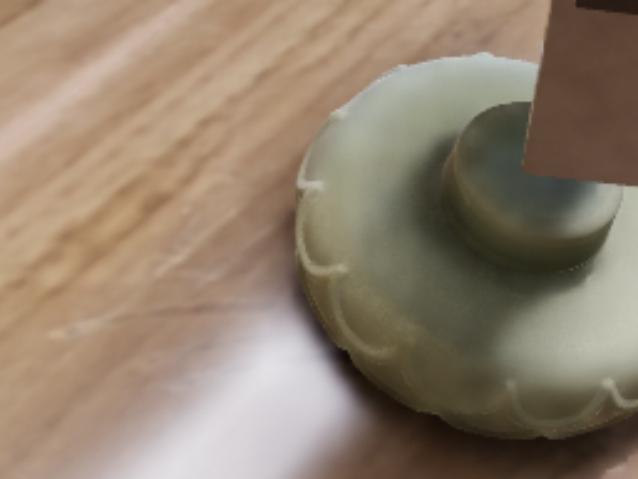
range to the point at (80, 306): 9.8 inches
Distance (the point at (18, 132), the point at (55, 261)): 1.0 inches
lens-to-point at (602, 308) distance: 9.6 inches
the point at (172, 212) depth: 10.3 inches
